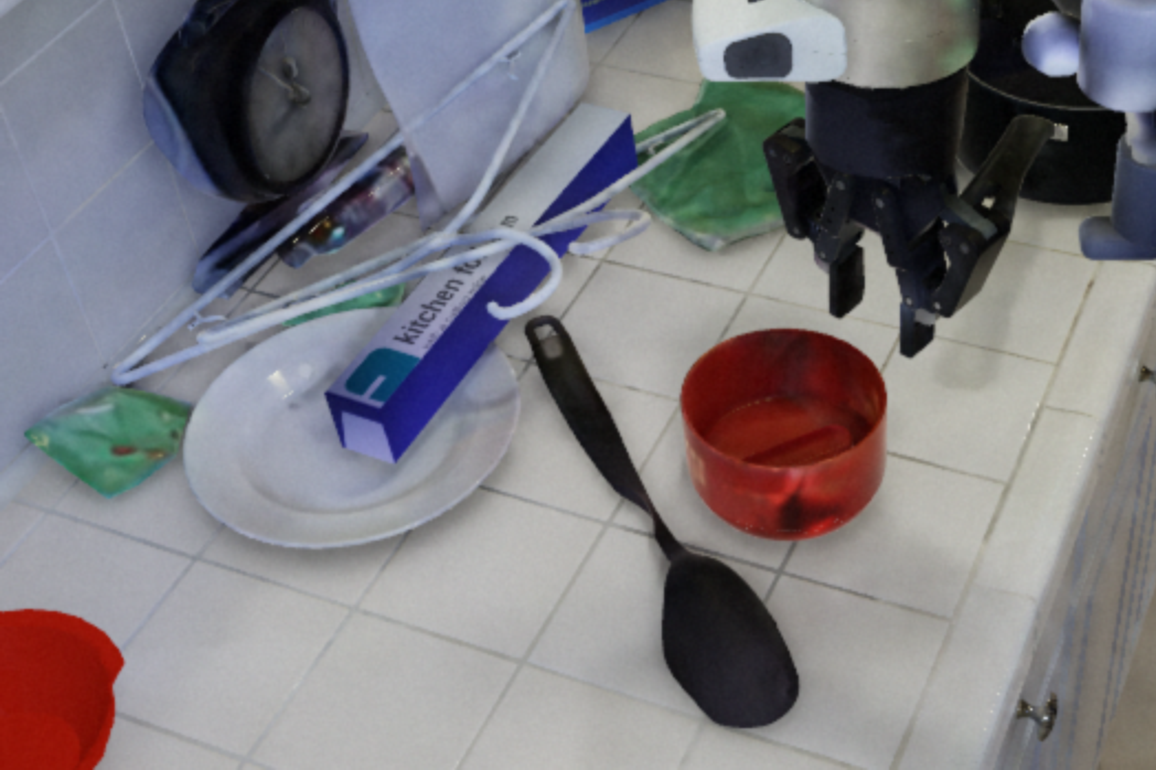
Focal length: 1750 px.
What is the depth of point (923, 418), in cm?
110.7
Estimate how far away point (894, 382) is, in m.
1.132
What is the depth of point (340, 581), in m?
1.038
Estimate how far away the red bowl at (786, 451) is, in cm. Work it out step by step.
Real size ≈ 11.7 cm
Opposite edges: (683, 434), (886, 434)
Size in pixels = 886 − 683 = 203 px
Distance = focal length × real size ÷ size in pixels = 1750 × 11.7 ÷ 203 = 100.9 cm
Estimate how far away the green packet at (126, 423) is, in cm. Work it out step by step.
Real size ≈ 8.1 cm
Opposite edges: (66, 469), (165, 395)
Size in pixels = √((165 − 66)² + (469 − 395)²) = 124 px
Distance = focal length × real size ÷ size in pixels = 1750 × 8.1 ÷ 124 = 114.3 cm
